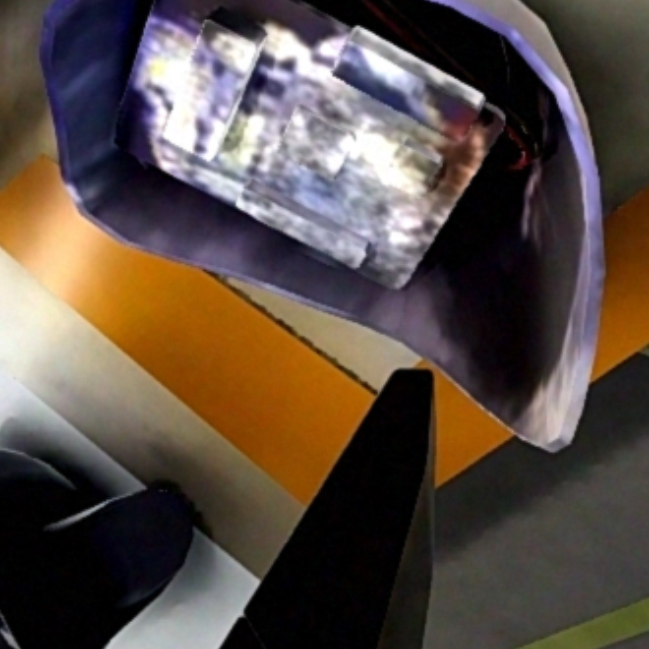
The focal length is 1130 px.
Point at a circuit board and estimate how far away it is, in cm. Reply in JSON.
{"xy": [321, 138], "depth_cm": 17.0}
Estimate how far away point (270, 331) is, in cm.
26.1
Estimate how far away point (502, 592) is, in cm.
169.0
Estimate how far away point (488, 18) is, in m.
0.15
